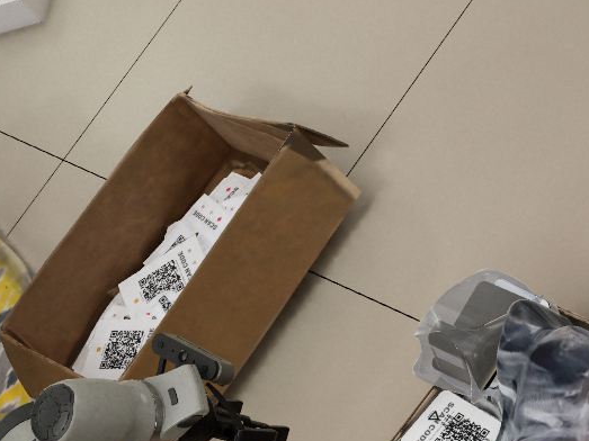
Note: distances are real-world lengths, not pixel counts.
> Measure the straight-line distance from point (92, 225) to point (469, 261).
2.1 feet
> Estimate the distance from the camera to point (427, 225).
12.7 feet
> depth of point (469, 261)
12.4 feet
